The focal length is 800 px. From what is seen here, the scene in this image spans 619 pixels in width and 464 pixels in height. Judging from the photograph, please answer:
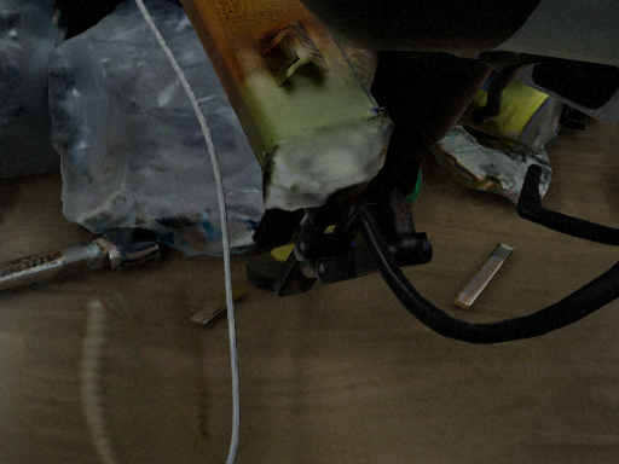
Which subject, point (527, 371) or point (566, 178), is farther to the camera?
point (566, 178)

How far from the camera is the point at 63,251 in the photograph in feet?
1.54

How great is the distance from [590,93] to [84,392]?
0.29 meters

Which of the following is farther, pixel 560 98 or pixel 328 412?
pixel 328 412

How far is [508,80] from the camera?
0.854ft

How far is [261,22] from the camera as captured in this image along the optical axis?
258 mm

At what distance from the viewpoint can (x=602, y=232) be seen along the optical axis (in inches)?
9.86

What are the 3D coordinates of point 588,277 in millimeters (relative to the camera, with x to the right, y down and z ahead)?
(168, 27, 483)

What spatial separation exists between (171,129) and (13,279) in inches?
4.87

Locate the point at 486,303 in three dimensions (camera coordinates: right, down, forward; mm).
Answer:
(103, 42, 467)

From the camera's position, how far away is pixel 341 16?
15.5 cm

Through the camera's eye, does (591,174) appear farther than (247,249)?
Yes

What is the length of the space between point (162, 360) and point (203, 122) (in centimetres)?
13.0

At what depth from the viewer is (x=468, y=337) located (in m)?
0.19

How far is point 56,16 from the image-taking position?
19.66 inches

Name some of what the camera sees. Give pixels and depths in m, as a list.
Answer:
- spanner [93, 255]: 0.468 m
- metal strip [503, 251]: 0.489 m

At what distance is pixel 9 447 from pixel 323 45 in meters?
0.27

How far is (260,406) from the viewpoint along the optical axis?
1.364ft
